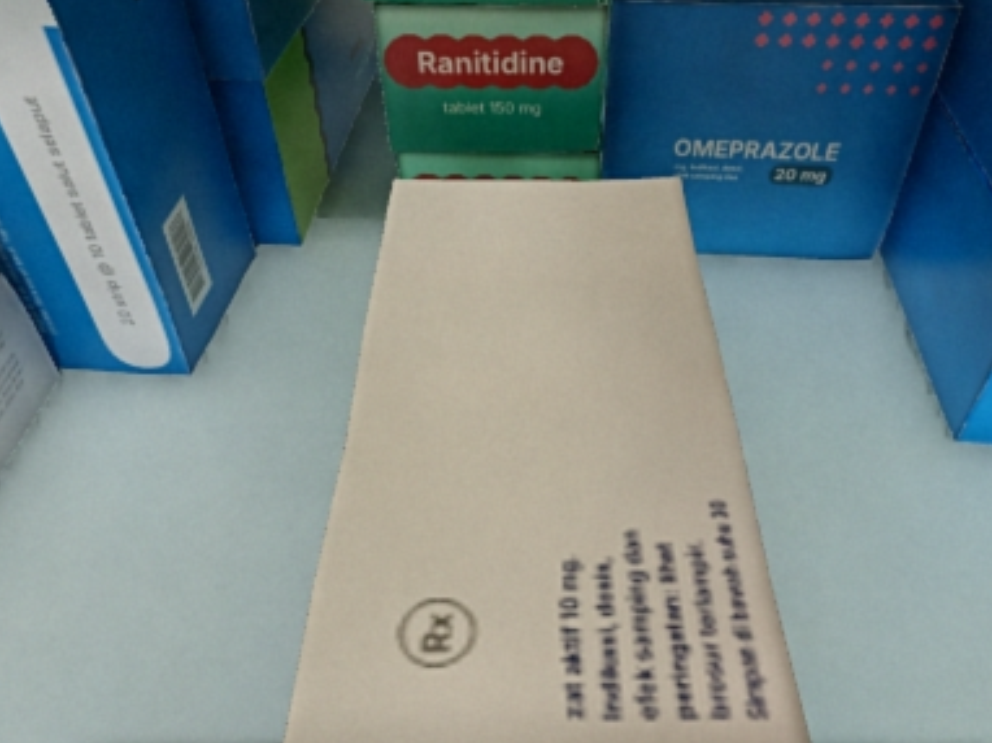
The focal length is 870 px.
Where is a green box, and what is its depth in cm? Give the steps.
Pixel: (476, 61)
Opposite edges: (382, 81), (604, 57)
Size in the image = √((604 − 382)² + (81 − 57)²) = 223 px
True size ≈ 6.5 cm
Depth = focal length × true size / size in the image = 870 × 6.5 / 223 = 25.4 cm
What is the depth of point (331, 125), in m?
0.340
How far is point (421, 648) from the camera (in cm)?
13.5
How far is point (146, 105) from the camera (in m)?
0.228
